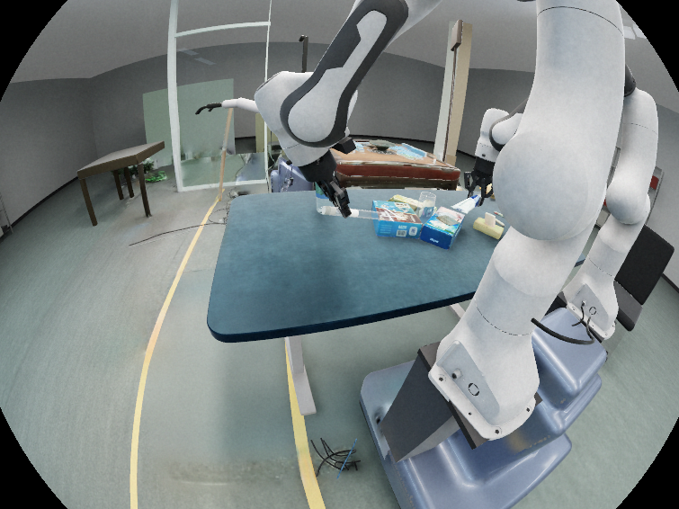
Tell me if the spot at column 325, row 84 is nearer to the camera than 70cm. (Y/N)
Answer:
Y
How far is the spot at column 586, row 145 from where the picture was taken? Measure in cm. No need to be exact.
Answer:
around 13cm
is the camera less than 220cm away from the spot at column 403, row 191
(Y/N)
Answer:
Y
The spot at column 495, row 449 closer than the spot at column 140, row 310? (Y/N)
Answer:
Y
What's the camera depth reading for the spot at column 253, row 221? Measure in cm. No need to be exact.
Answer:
around 81cm
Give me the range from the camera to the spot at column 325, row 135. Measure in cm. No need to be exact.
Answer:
around 33cm
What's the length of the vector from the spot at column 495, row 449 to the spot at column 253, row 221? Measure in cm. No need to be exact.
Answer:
around 98cm
